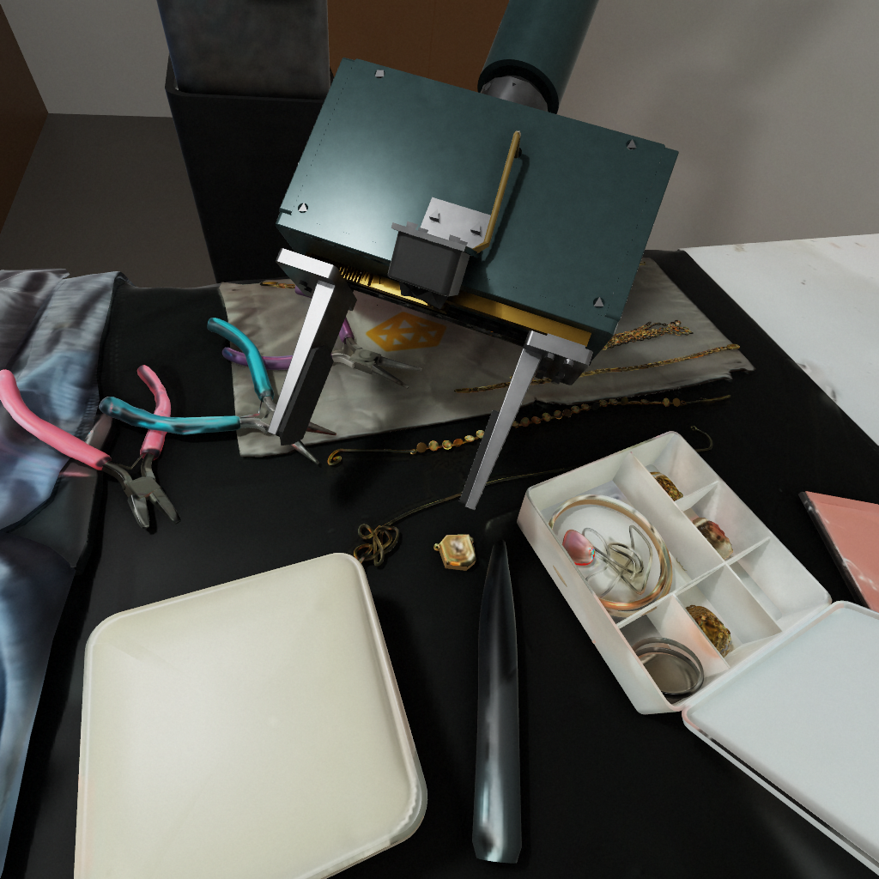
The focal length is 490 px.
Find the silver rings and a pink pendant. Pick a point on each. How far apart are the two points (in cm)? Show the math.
Silver rings: pixel (682, 680), depth: about 21.6 cm
Pink pendant: pixel (584, 548), depth: about 25.8 cm
Gap in the image plane: about 5.8 cm
Depth gap = 25.8 - 21.6 = 4.2 cm
Total distance = sqrt(gap in the image plane^2 + depth gap^2) = sqrt(5.8^2 + 4.2^2) = 7.2 cm
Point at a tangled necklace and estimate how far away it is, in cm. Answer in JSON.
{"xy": [376, 538], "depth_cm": 24.8}
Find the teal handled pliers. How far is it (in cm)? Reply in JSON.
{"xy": [114, 406], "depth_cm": 25.8}
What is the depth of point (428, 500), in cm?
27.3
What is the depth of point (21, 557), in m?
0.21
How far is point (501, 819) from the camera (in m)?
0.17
